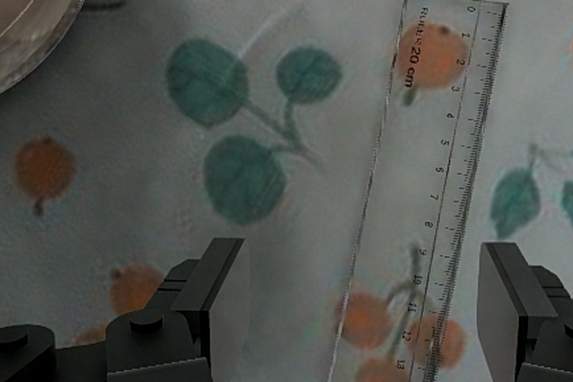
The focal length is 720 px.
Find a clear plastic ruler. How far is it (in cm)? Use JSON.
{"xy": [386, 308], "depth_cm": 25.5}
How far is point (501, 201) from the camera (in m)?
0.26
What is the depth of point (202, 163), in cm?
27.0
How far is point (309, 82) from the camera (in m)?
0.27
